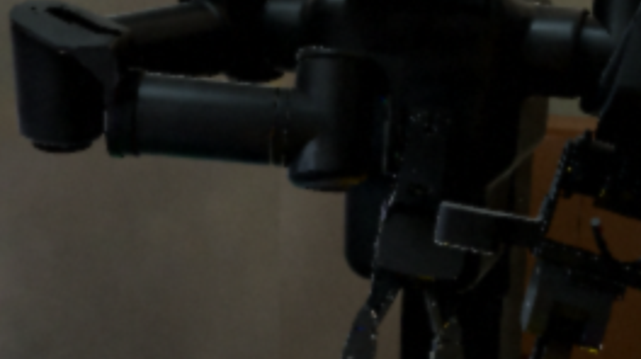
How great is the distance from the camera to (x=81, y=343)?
1382 millimetres

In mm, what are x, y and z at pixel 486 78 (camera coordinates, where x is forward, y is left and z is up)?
(870, -177, 107)

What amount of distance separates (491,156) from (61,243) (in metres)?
0.724

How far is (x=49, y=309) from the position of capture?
131.5 cm

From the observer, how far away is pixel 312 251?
207.4 cm

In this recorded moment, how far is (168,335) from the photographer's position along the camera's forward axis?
158.5cm

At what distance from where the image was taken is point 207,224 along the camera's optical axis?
166.2cm

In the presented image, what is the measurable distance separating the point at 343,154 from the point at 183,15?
11.87 inches

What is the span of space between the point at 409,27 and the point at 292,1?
170 mm

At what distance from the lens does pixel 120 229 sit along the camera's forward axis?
143.8 centimetres

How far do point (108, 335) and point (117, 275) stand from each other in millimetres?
100

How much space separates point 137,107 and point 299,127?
14.0 cm

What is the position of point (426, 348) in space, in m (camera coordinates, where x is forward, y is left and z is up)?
(1.189, -0.154, -0.243)

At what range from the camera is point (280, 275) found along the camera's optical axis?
1.942 m

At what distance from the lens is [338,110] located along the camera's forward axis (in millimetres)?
762

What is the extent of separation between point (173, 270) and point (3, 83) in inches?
19.87

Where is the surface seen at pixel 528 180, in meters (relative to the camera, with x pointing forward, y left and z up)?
(1.224, -0.313, -0.002)

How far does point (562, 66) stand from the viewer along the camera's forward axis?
0.846 m
